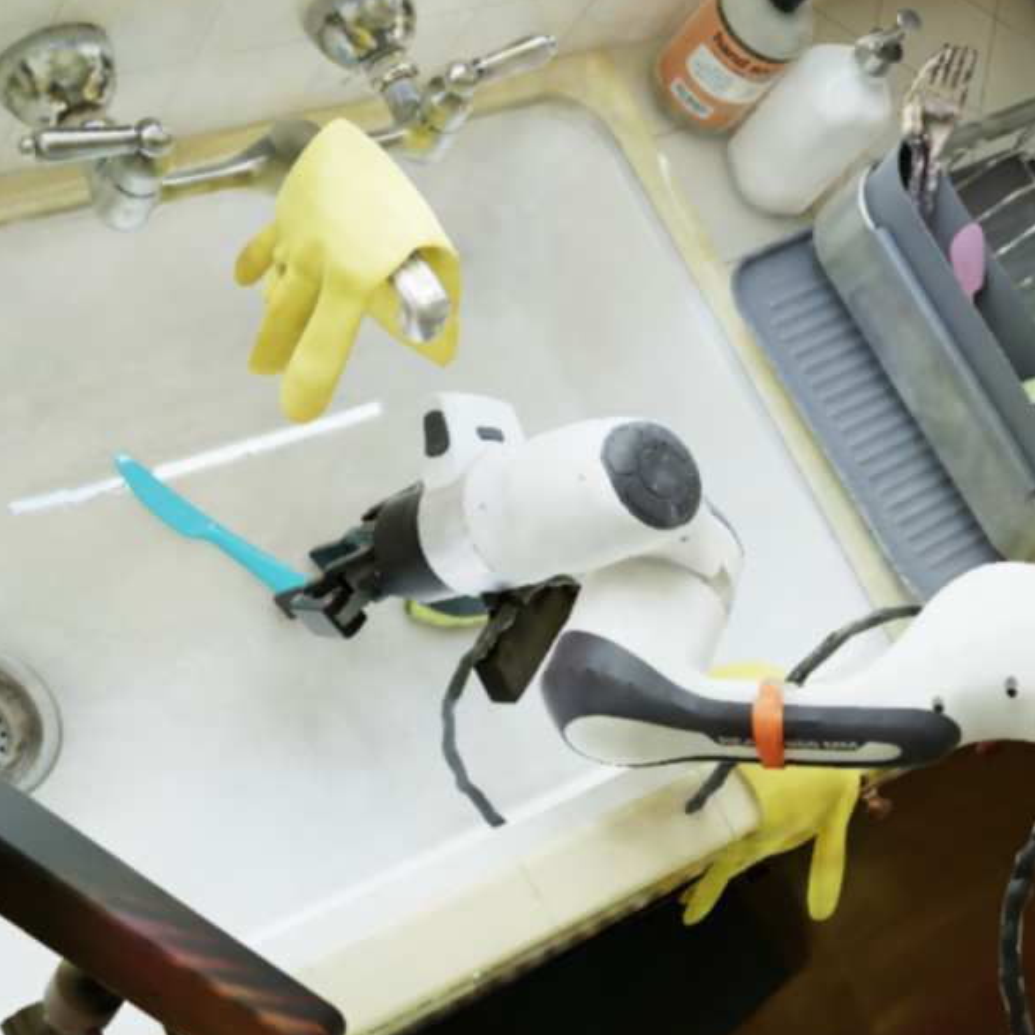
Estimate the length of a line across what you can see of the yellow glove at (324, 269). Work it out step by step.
Real span ≈ 11.4 cm
Opposite edges: (261, 295), (438, 224)
Apparent span = √((438 − 261)² + (295 − 224)²) = 191 px
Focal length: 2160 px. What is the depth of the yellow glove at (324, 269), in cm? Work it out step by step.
Distance from the camera = focal length × real span ÷ apparent span = 2160 × 11.4 ÷ 191 = 128.9 cm
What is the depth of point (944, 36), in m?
1.811
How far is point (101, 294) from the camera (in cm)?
141.1
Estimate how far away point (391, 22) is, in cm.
131.5
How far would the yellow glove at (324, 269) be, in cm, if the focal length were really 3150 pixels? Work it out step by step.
Distance from the camera = focal length × real span ÷ apparent span = 3150 × 11.4 ÷ 191 = 188.0 cm
